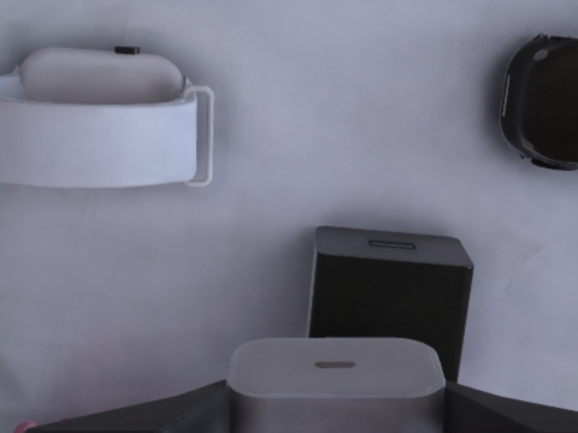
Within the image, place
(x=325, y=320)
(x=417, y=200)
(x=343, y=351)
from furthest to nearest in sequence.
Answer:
(x=417, y=200)
(x=325, y=320)
(x=343, y=351)

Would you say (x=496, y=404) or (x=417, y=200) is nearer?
(x=496, y=404)

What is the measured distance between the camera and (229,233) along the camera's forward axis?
0.252 m

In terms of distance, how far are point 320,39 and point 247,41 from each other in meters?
0.020

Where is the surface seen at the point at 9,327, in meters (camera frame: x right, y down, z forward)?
(-0.082, 0.033, 0.262)

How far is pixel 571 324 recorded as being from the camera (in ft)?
0.842

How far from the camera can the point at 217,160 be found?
9.73 inches

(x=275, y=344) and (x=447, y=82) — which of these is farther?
(x=447, y=82)

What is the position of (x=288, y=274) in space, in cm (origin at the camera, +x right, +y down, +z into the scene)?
(0.0, 1.7, 25.5)

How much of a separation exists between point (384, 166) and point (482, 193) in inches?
1.13

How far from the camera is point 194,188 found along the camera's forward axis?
249 millimetres

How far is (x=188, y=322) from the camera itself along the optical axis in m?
0.260

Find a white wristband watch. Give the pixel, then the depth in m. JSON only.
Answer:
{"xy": [145, 110], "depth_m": 0.205}

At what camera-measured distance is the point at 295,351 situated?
0.605 feet

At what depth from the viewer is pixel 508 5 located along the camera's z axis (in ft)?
0.767

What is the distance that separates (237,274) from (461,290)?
0.219 feet

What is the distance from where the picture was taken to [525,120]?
22.5 centimetres
